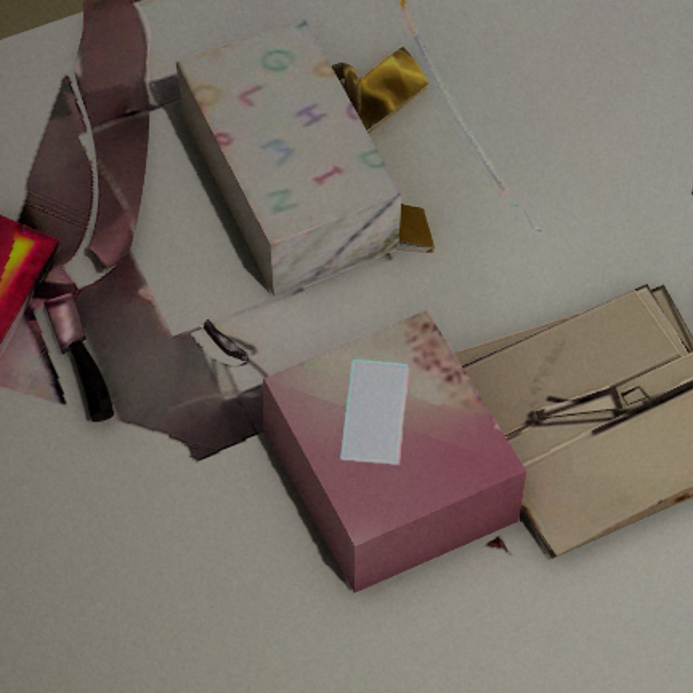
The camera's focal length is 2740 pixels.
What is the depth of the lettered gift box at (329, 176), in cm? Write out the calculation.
Actual size ≈ 11.8 cm
Edge pixels: (283, 25), (356, 264)
Apparent size = √((356 − 283)² + (264 − 25)²) = 250 px
Distance from the camera = focal length × actual size / apparent size = 2740 × 11.8 / 250 = 129.3 cm
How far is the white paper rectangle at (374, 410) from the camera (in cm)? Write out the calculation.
Actual size ≈ 2.5 cm
Edge pixels: (346, 408), (404, 414)
Apparent size = √((404 − 346)² + (414 − 408)²) = 58 px
Distance from the camera = focal length × actual size / apparent size = 2740 × 2.5 / 58 = 118.1 cm
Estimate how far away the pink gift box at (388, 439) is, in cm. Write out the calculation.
Actual size ≈ 10.2 cm
Edge pixels: (338, 348), (450, 550)
Apparent size = √((450 − 338)² + (550 − 348)²) = 231 px
Distance from the camera = focal length × actual size / apparent size = 2740 × 10.2 / 231 = 121.0 cm
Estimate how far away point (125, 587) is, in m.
1.20
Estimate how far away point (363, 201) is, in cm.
123.9
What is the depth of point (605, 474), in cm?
122.3
